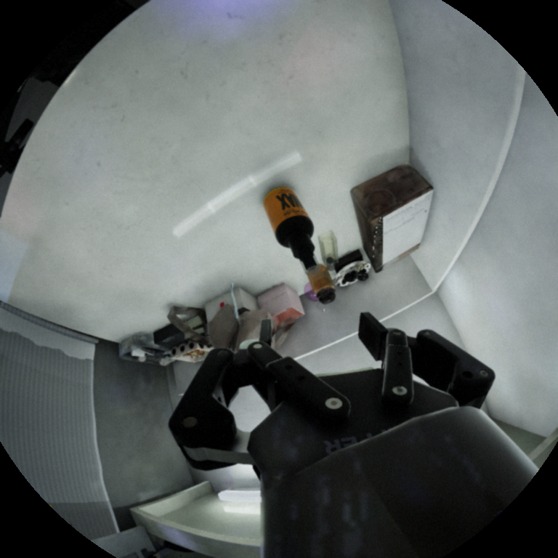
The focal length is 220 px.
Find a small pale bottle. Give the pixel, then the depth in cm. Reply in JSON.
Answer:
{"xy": [331, 250], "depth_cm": 41.2}

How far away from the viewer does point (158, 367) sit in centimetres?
66.2

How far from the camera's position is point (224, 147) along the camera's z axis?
21.3cm

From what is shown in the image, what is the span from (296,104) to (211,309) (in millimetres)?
417

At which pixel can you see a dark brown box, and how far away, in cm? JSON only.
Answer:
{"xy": [387, 195], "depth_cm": 28.6}

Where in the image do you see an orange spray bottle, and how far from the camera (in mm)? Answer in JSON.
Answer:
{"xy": [279, 211], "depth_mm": 258}

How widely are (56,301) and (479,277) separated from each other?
0.796 metres

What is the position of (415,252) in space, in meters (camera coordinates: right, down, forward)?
(0.330, -0.064, 0.463)

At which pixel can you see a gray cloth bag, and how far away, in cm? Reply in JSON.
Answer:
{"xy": [221, 331], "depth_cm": 40.0}

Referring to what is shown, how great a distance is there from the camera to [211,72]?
0.447ft

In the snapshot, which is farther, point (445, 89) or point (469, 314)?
point (469, 314)

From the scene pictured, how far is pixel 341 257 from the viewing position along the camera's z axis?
1.611 feet

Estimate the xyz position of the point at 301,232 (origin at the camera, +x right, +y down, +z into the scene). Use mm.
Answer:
(25, -53, 250)

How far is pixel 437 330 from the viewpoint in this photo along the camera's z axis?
436mm

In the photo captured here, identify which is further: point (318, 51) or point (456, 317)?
point (456, 317)

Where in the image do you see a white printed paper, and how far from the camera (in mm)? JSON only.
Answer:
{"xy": [414, 219], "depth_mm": 317}

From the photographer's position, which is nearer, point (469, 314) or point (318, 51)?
point (318, 51)

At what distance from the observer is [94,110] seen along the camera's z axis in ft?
0.381

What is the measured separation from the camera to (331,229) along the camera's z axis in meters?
0.398

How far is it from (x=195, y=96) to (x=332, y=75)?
144 millimetres

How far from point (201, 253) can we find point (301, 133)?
236mm

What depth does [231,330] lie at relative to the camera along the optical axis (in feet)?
1.301
